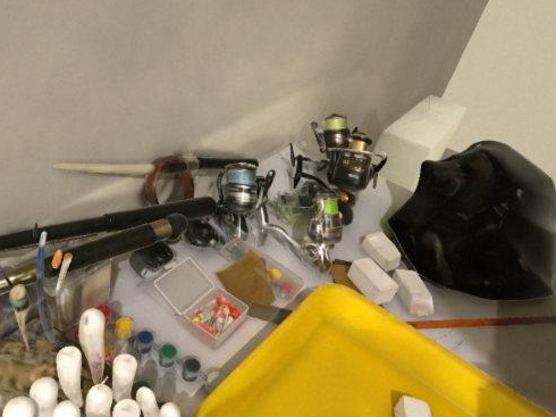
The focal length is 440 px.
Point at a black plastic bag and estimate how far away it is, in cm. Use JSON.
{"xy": [488, 193], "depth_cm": 64.4}
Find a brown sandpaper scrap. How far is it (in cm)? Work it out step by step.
Position in the image: (246, 291)
Opposite edges: (235, 262), (264, 304)
Size in the image = √((264 − 235)² + (304 − 262)²) = 51 px
Actual size ≈ 6.9 cm
Depth = focal length × actual size ÷ size in the image = 440 × 6.9 ÷ 51 = 59.5 cm
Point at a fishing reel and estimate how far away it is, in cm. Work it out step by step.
Position in the image: (243, 198)
Opposite edges: (230, 236), (249, 163)
Size in the image = √((249 − 230)² + (236 − 163)²) = 75 px
Actual size ≈ 11.0 cm
Depth = focal length × actual size ÷ size in the image = 440 × 11.0 ÷ 75 = 64.5 cm
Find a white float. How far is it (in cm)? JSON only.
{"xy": [127, 410], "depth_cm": 30.6}
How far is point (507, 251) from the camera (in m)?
0.63
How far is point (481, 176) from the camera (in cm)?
65.8
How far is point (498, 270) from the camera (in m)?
0.63
